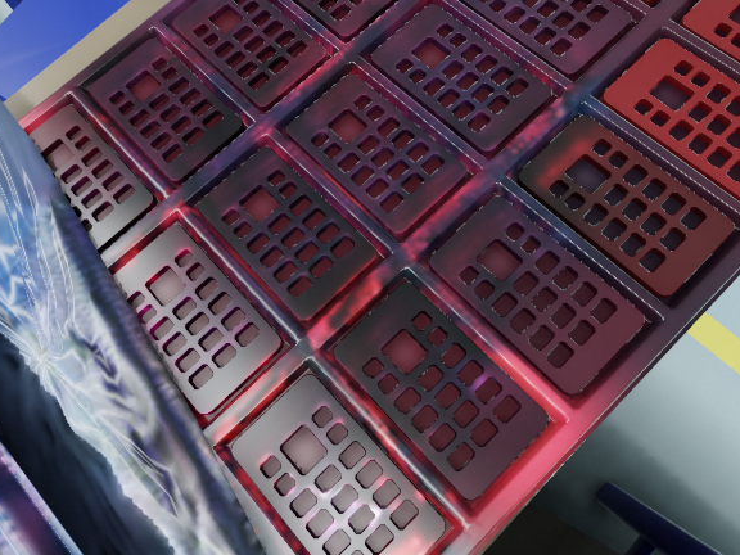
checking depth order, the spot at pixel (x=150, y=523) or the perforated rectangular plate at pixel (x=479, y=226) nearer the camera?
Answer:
spot at pixel (x=150, y=523)
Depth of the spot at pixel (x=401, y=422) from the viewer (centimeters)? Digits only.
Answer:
26.3
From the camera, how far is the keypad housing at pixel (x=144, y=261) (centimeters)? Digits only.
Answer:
30.0
